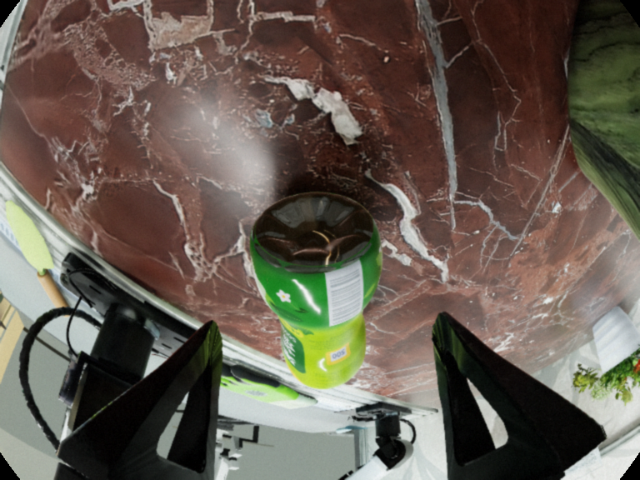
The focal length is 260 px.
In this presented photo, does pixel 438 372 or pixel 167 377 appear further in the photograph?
pixel 438 372

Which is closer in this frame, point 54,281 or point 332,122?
point 332,122

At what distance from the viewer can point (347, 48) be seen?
0.314 feet

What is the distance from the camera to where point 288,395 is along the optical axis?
1.235 ft

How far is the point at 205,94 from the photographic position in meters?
0.108

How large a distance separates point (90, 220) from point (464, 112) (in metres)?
0.274

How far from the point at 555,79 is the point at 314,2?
13.8 cm

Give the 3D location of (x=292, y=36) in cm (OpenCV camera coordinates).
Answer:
(-1.2, -8.9, 9.2)

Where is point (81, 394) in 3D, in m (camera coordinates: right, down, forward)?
(-0.190, 0.123, 0.123)

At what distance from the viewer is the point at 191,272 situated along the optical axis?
200 mm

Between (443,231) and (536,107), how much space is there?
0.104 m

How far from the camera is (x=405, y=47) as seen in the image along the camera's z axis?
0.306 feet

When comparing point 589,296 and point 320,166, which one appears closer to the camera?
point 320,166

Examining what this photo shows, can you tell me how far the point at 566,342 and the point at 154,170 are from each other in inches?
29.99

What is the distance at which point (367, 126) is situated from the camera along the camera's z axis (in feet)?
0.399

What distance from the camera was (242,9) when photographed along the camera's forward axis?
3.20 inches

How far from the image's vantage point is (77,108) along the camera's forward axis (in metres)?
0.100
